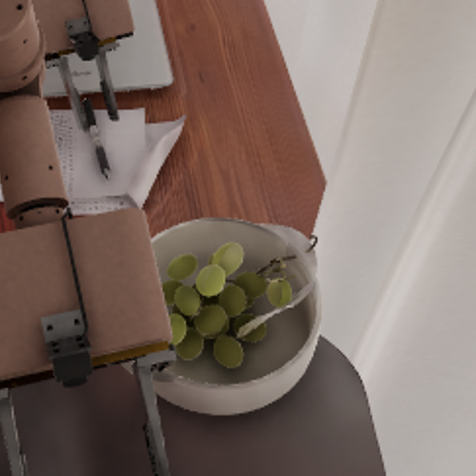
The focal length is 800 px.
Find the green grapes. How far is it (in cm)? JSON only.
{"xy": [200, 314], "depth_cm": 65.2}
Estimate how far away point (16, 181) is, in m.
0.58
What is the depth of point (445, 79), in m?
0.64
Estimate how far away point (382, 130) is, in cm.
67.2
